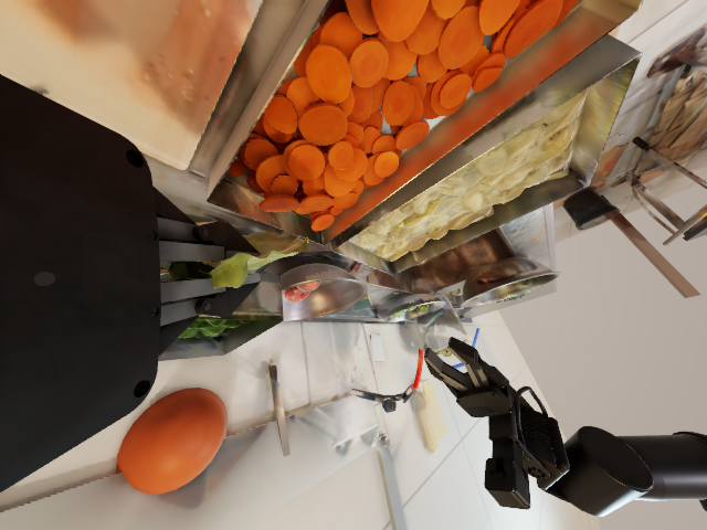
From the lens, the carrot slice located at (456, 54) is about nineteen centimetres away.
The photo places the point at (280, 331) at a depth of sixty-two centimetres.
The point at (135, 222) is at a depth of six centimetres.
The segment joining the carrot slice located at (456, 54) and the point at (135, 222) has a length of twenty-six centimetres.
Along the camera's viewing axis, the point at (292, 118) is nineteen centimetres out.
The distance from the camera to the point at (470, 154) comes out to twenty-four centimetres.
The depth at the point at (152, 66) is sixteen centimetres.
